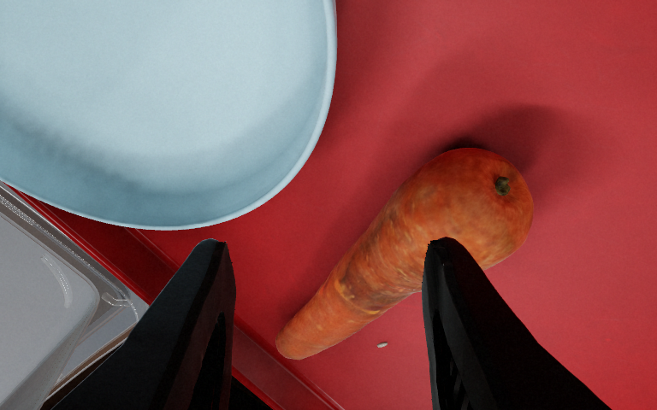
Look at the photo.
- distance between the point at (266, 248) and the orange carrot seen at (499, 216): 4.6 in
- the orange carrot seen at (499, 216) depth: 8.4 in
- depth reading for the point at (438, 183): 8.6 in
